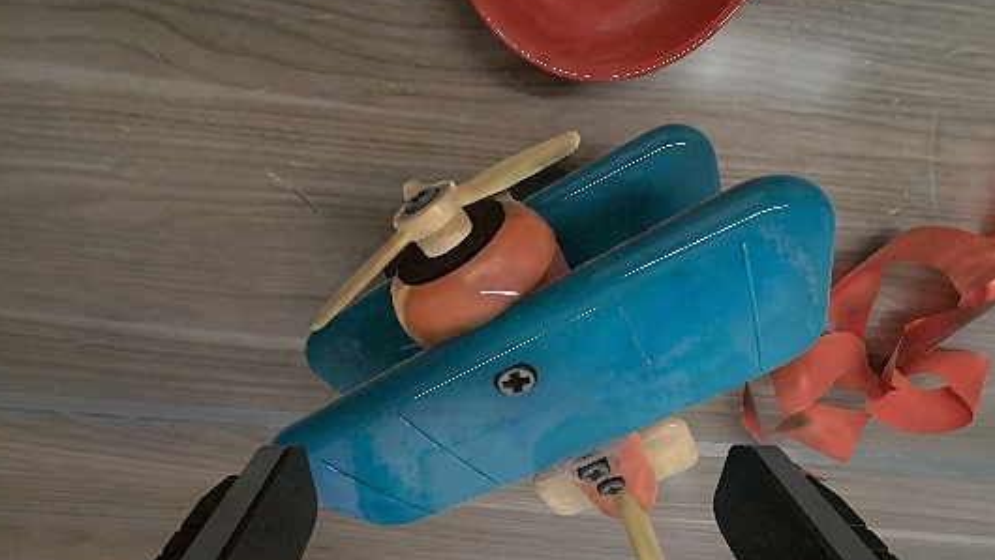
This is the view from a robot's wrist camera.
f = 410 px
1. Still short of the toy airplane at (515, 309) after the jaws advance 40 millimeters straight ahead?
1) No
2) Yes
2)
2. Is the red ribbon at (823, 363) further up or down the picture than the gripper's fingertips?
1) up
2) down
1)
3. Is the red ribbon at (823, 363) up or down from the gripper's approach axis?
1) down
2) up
1)
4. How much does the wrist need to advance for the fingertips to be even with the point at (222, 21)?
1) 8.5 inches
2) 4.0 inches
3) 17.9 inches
1)
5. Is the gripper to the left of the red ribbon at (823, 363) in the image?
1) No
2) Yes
2)
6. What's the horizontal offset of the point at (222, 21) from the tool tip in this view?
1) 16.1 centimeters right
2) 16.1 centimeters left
2)
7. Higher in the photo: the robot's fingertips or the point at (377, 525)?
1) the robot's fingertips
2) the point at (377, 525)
1)
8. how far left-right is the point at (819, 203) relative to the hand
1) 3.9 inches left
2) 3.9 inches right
2)
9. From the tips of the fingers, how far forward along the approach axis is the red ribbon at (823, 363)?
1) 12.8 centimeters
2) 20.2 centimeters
2)
